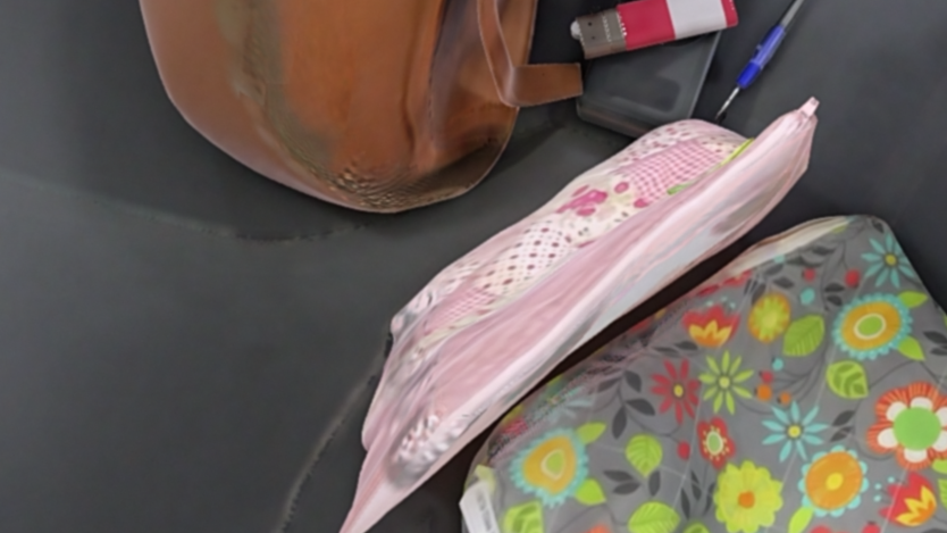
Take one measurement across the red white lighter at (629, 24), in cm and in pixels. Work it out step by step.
True span ≈ 8.1 cm
Endpoints: (573, 36), (733, 3)
Apparent span = √((733 - 573)² + (36 - 3)²) = 163 px
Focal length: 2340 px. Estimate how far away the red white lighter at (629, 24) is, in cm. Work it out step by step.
Distance from the camera = focal length × true span / apparent span = 2340 × 8.1 / 163 = 116.3 cm
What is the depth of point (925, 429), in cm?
108.6
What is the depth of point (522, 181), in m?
1.180
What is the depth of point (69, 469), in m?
1.141
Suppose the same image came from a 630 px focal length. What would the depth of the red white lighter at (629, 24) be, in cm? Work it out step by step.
Distance from the camera = focal length × true span / apparent span = 630 × 8.1 / 163 = 31.3 cm
